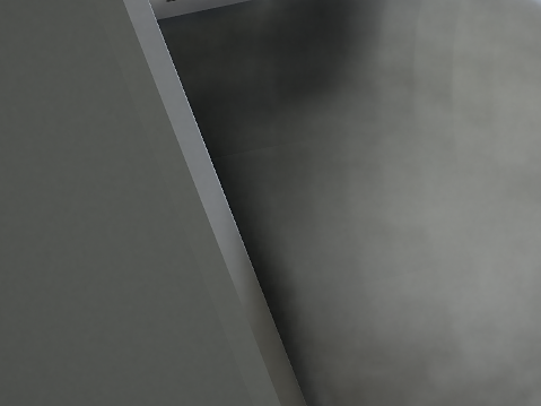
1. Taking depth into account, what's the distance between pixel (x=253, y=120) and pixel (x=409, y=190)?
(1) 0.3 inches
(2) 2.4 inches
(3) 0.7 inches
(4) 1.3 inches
(4) 1.3 inches
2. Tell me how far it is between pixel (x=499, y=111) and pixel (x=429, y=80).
0.5 inches
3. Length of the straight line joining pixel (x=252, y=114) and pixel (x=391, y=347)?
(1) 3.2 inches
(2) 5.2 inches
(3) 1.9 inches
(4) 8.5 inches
(3) 1.9 inches
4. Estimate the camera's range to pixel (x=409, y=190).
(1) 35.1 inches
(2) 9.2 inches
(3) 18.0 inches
(3) 18.0 inches
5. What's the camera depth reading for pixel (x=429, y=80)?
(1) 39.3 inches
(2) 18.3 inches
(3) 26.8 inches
(2) 18.3 inches
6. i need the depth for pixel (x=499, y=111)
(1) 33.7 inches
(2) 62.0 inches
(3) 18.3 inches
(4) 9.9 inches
(3) 18.3 inches
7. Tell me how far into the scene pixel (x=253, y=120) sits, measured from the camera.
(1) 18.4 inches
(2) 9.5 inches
(1) 18.4 inches
